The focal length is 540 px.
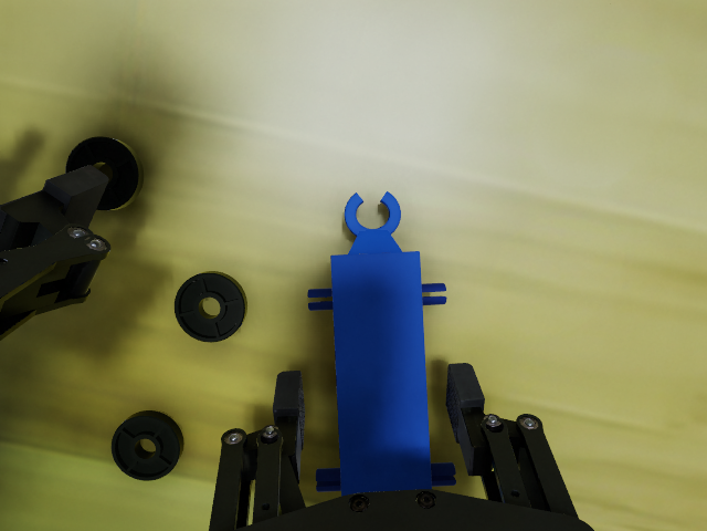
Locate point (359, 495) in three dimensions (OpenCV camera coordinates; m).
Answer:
(0.001, 0.056, 0.132)

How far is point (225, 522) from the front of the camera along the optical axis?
0.13m

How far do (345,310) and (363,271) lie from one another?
0.048ft

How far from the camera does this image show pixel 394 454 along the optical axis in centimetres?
18.2

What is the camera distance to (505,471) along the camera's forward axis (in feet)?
0.46

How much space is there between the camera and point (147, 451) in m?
0.22

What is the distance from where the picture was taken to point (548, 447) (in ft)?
0.48

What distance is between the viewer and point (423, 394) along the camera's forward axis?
0.599 feet

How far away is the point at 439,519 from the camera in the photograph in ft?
0.41

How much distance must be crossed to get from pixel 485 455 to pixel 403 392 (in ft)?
0.12

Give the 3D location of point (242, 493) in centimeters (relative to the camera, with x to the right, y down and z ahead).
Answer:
(-3.2, 6.5, 15.6)

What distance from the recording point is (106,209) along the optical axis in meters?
0.20

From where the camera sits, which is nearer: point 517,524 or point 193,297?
point 517,524

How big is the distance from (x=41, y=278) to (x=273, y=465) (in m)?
0.07

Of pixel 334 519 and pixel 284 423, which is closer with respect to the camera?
pixel 334 519

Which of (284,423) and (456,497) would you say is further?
(284,423)

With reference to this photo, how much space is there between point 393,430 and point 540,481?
56 millimetres

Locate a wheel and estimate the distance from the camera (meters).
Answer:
[137, 460], 0.213 meters
